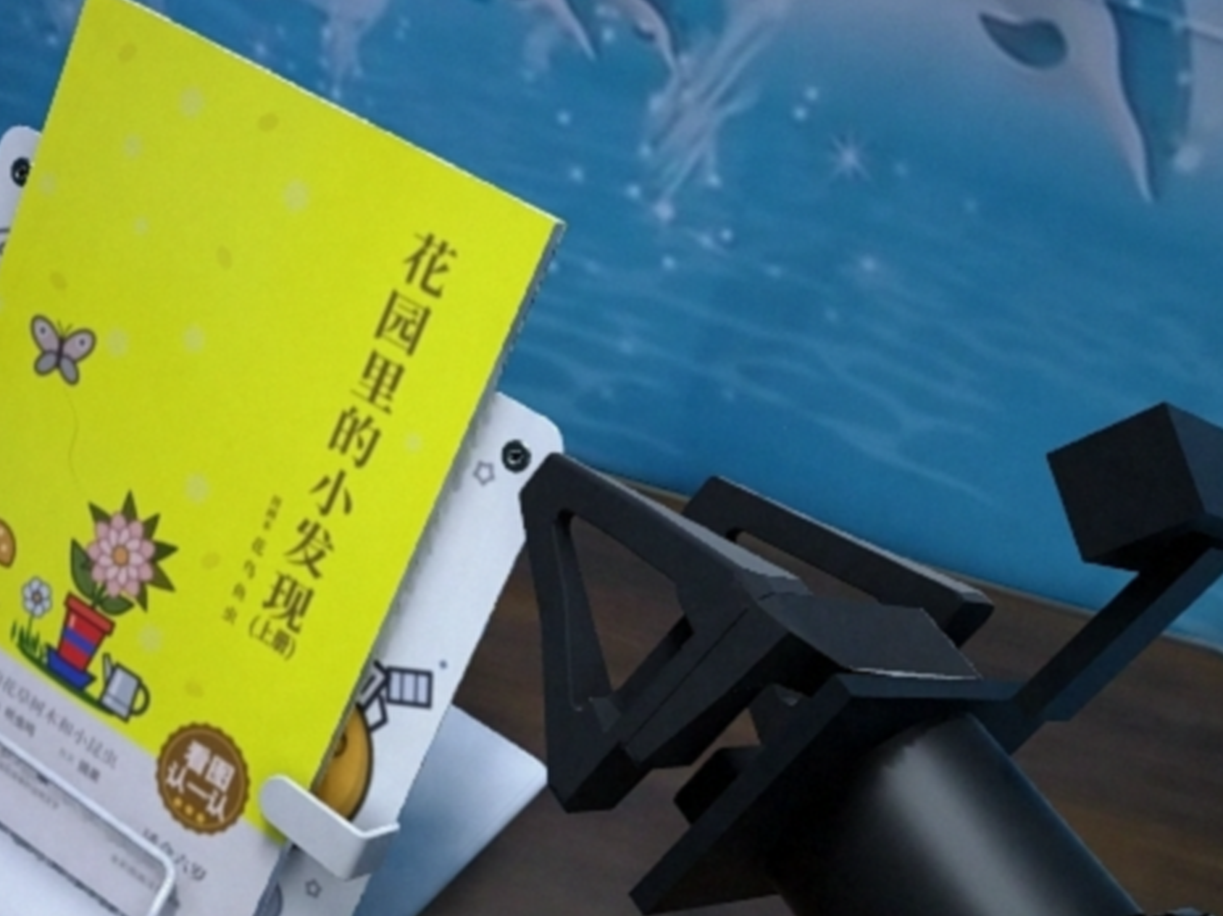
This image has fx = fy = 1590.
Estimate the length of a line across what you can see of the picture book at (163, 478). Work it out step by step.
Physical size ≈ 21.6 cm
Opposite edges: (39, 760), (329, 103)
Apparent size = √((329 - 39)² + (760 - 103)²) = 718 px
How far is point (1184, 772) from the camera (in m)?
0.610
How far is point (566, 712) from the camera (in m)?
0.336
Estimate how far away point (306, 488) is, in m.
0.442
